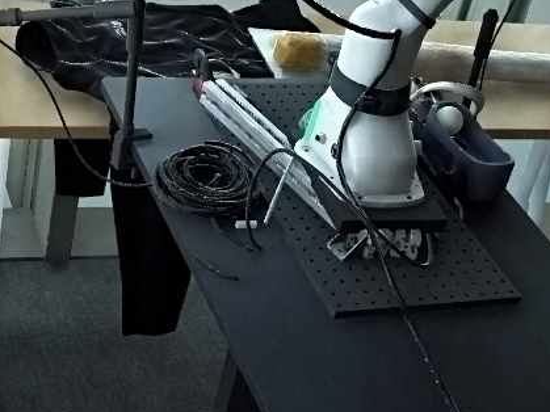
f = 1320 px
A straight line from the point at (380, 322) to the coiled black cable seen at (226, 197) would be 1.0ft long.
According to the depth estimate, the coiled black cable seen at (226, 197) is 6.3ft from the camera.
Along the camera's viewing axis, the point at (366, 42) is 6.2ft out.
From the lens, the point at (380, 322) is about 5.9ft away.
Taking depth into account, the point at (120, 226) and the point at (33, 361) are 1.7ft apart.
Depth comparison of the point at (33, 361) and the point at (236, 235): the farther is the point at (33, 361).
